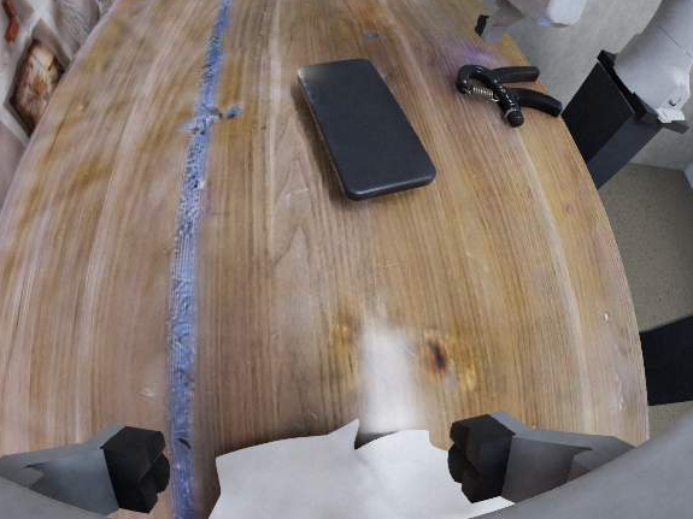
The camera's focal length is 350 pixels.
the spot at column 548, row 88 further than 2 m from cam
no

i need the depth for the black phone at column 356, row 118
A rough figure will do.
0.29 m

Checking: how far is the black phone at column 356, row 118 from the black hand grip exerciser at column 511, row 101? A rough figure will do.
0.21 m

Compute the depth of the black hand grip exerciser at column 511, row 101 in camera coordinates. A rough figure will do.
0.36 m

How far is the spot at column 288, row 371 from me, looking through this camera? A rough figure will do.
0.25 m

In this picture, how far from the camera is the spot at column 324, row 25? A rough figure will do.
0.41 m

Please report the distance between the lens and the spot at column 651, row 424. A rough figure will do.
1.08 m

